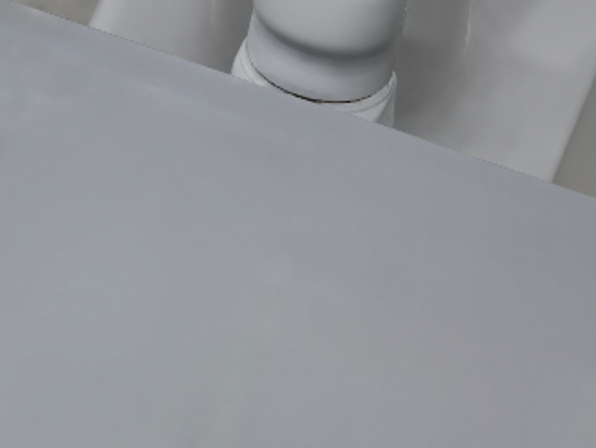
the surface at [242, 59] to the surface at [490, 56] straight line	2.2 ft.
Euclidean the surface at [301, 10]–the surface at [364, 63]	0.2 ft.
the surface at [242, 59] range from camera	6.6 ft.
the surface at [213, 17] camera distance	8.6 ft.
